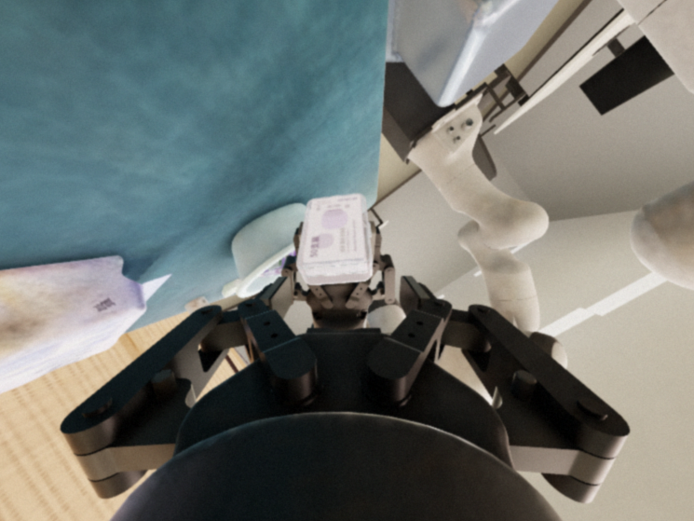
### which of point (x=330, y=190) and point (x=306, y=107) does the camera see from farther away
Point (x=330, y=190)

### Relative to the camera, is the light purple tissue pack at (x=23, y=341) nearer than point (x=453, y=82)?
Yes

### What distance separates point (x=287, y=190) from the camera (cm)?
35.8 centimeters

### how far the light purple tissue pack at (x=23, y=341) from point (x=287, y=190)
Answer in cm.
30.8 centimeters

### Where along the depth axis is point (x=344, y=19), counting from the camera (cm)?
16.9 centimeters

